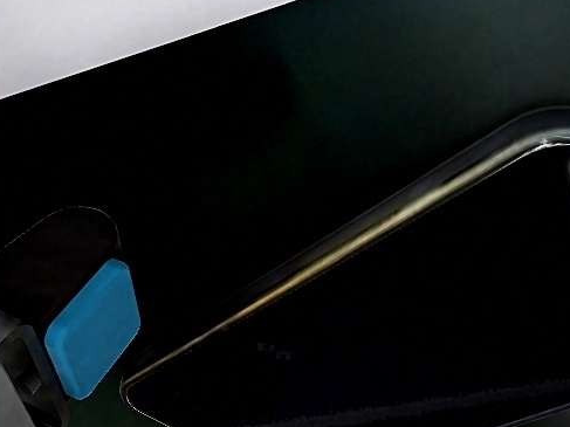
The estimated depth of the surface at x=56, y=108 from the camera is 13.7 centimetres.
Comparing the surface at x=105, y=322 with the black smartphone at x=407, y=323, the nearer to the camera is the surface at x=105, y=322.
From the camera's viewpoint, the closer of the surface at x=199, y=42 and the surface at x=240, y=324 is the surface at x=199, y=42.
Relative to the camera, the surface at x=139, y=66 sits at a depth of 12.5 centimetres.
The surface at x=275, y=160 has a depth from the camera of 13.7 centimetres.
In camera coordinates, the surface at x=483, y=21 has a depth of 10.7 centimetres.
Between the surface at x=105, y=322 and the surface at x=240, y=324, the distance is 5.0 centimetres.
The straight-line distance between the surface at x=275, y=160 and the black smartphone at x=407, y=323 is 4.9 centimetres.
